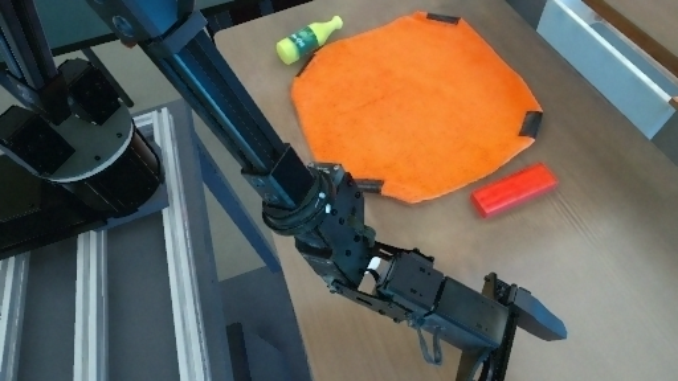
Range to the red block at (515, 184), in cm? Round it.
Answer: 42 cm
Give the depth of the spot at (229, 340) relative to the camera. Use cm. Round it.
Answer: 62 cm
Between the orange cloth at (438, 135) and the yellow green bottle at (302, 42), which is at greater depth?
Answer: the yellow green bottle
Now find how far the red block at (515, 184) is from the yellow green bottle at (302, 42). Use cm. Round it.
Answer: 34 cm
